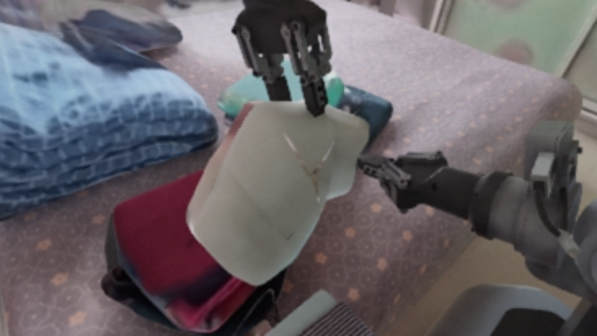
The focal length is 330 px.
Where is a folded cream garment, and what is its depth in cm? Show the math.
Pixel: (238, 190)
Edge pixels: (222, 267), (315, 117)
Size in the image = √((315 − 222)² + (267 − 117)²) = 176 px
Physical size ≈ 17.5 cm
Distance from the camera = focal length × physical size ÷ size in the image = 330 × 17.5 ÷ 176 = 32.8 cm
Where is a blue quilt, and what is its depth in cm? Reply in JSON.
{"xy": [22, 149], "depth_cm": 62.0}
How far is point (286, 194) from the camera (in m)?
0.32
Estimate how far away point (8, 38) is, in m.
0.85
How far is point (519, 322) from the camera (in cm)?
80.4
